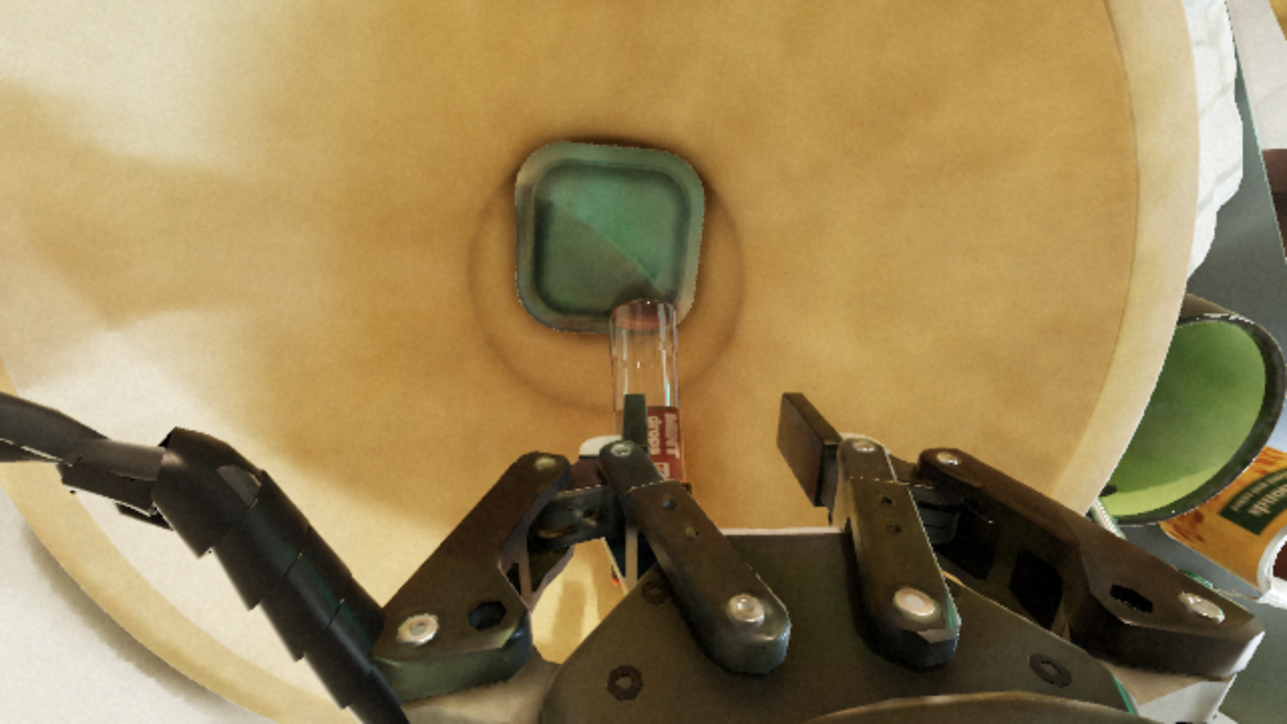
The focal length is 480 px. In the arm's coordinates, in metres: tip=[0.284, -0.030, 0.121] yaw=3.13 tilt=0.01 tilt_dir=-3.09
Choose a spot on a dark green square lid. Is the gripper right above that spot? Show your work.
Dark green square lid: at (616, 234)
Spot straight below the gripper: (676, 336)
Offset right in the picture ≈ -0.033 m
Offset up in the picture ≈ 0.056 m
Picture right, in the arm's axes = (cos(yaw), sin(yaw)) = (cos(3.13), sin(3.13)) = (-1.000, 0.012)
Picture up, in the arm's axes = (-sin(yaw), cos(yaw)) = (-0.012, -1.000)
Move = offset right * picture right + offset up * picture up = -0.033 * (-1.000, 0.012) + 0.056 * (-0.012, -1.000) = (0.032, -0.056) m
Goal = tip + move = (0.284, -0.030) + (0.032, -0.056) = (0.316, -0.086) m
Length of the move = sqrt(0.032^2 + (-0.056)^2) = 0.064 m
Lined up (within 0.02 m)? 0.064 >= 0.02, so no
